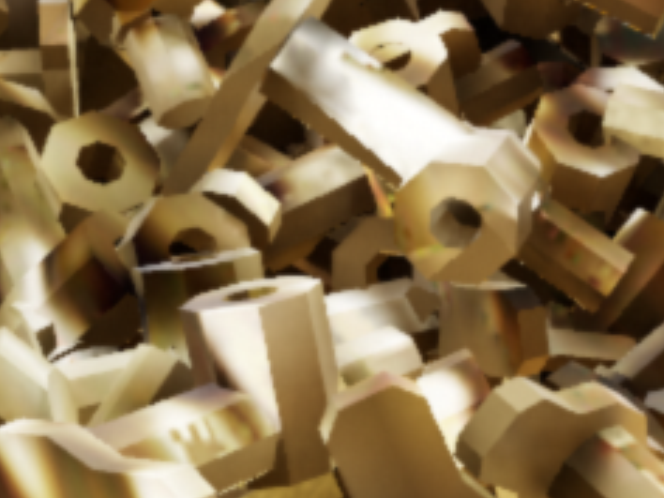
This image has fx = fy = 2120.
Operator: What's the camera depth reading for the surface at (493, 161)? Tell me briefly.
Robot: Close to 22 cm.
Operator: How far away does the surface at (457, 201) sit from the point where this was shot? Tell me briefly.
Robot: 23 cm, roughly.
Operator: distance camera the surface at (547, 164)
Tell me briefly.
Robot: Roughly 26 cm.
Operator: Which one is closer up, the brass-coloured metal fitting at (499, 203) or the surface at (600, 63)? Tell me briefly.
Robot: Should be the brass-coloured metal fitting at (499, 203).
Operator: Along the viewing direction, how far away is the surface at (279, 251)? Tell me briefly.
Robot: Estimated at 25 cm.
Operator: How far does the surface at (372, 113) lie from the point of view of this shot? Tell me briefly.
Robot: Roughly 23 cm from the viewpoint.
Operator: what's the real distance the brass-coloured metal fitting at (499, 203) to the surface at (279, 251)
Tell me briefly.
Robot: Straight line: 3 cm.
